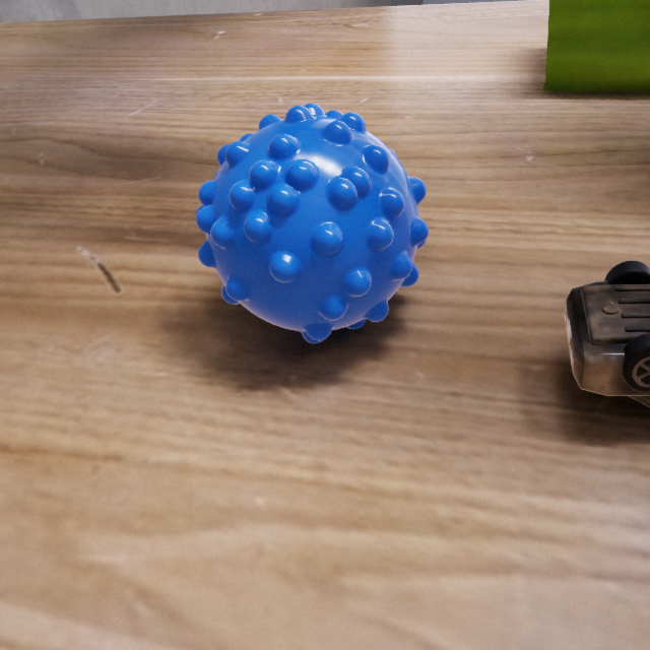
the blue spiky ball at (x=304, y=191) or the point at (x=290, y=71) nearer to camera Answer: The blue spiky ball at (x=304, y=191).
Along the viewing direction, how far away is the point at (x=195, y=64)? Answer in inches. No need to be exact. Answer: 16 inches.
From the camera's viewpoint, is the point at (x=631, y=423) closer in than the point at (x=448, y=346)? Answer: Yes.
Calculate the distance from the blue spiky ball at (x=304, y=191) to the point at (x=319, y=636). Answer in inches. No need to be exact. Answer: 4 inches.
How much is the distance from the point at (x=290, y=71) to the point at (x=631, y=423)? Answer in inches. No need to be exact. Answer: 11 inches.
